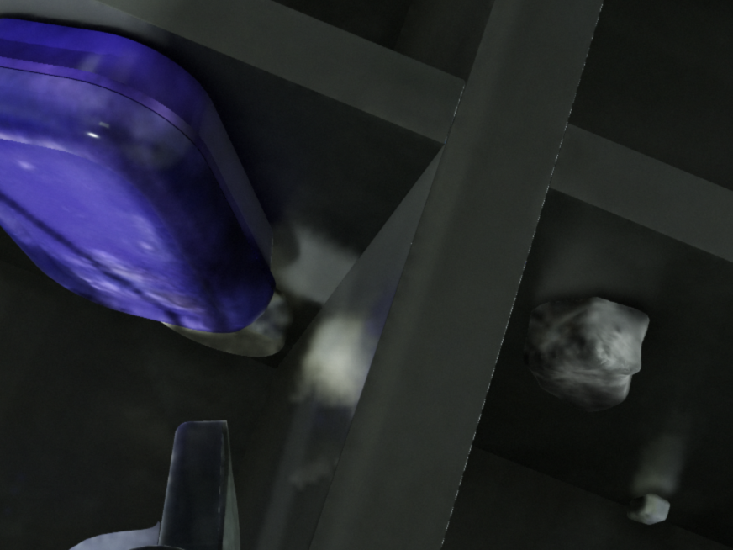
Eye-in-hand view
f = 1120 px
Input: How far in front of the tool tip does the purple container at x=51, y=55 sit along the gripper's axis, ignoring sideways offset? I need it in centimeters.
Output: The purple container at x=51, y=55: 9.1 centimeters.
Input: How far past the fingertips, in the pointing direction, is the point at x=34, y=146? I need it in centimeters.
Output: 9.0 centimeters ahead.
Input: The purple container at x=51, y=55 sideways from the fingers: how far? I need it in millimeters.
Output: My estimate is 76 millimeters to the left.
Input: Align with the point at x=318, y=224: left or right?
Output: Should be left.
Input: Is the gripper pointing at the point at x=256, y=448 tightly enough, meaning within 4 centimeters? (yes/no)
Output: no
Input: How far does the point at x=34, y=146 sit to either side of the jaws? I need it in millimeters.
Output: 81 millimeters to the left, roughly.
